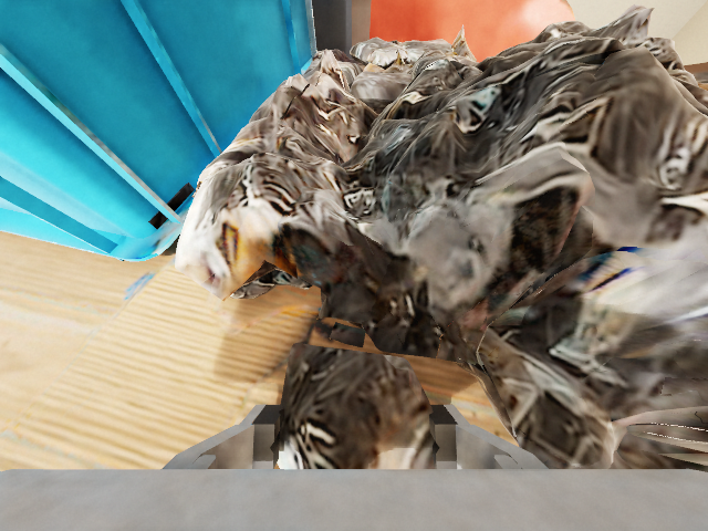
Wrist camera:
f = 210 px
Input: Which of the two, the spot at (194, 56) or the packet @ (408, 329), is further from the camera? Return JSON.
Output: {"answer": "spot at (194, 56)"}
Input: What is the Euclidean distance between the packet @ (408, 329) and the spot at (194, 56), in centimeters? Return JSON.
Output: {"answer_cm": 24.8}
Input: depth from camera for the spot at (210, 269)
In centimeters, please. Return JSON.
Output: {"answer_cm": 10.8}
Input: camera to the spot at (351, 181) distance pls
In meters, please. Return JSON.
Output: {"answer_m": 0.130}
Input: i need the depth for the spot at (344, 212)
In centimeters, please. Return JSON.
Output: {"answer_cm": 11.7}
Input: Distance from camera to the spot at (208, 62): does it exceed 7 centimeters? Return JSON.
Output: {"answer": true}
